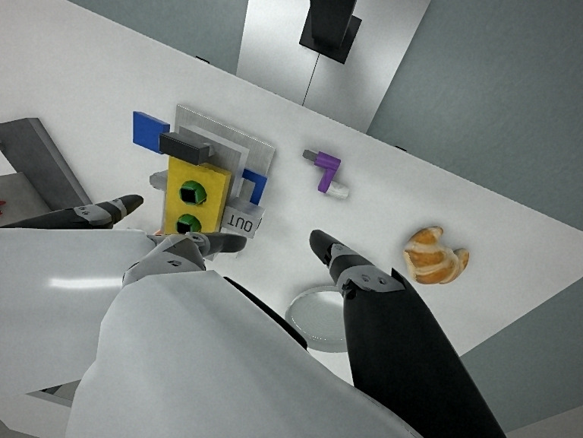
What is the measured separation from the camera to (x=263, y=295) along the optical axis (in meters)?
0.412

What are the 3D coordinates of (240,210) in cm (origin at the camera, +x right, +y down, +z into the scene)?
(-5.8, -1.0, 22.0)

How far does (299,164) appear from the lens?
11.09 inches

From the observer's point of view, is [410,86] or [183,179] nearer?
[183,179]

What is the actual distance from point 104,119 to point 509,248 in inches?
25.51

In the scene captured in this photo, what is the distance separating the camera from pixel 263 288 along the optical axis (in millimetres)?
403

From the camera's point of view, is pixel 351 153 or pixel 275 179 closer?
pixel 351 153

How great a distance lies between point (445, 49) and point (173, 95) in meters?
1.035

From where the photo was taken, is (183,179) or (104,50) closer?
(183,179)

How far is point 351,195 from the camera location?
294mm

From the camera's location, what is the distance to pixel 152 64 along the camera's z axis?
0.807 feet

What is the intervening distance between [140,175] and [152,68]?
15.7 cm

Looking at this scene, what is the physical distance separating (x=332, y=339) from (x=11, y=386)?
1.498ft

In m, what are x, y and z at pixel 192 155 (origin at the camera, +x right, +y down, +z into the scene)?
(-0.084, -0.053, 0.163)

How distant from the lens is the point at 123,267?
106 mm

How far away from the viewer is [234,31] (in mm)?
800

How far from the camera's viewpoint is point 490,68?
0.764 m
